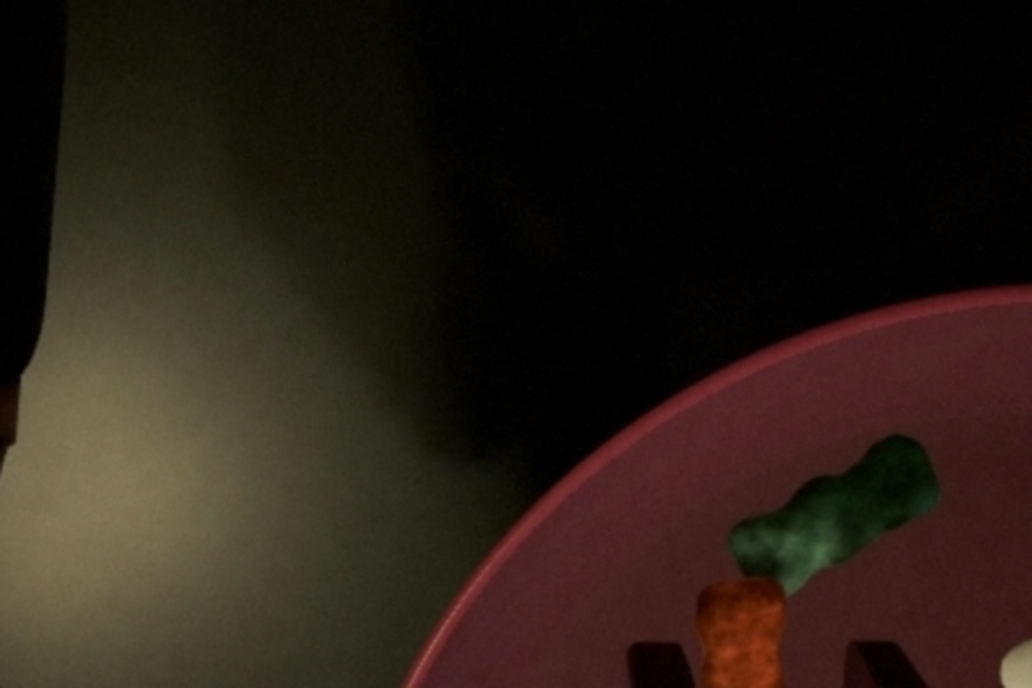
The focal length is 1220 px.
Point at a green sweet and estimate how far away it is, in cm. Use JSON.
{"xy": [823, 535], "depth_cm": 16.7}
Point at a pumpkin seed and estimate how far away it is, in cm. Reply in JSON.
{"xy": [1026, 677], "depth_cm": 17.7}
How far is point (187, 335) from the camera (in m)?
0.172
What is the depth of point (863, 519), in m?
0.168
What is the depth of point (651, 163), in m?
0.168
